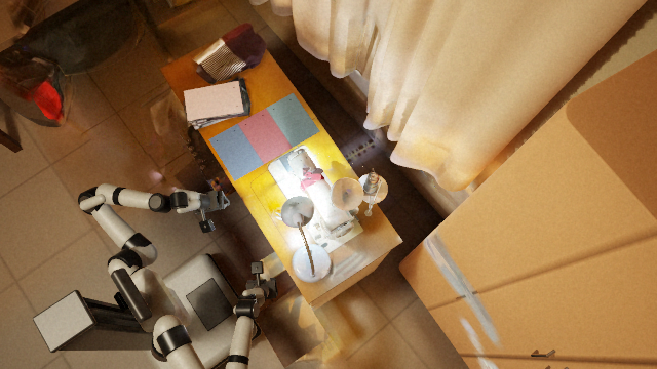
1. How far from the camera would you say pixel (225, 341) is?
About 7.4 ft
2. At what distance from the camera does the round shallow dish at (344, 199) appear?
About 5.5 ft
3. Depth to the light pink fabric swatch at (229, 104), please.
About 6.6 ft
4. How far is pixel (237, 161) from me, looking through this camera?
About 6.4 ft
5. Depth estimate for pixel (14, 92), please.
About 8.6 ft
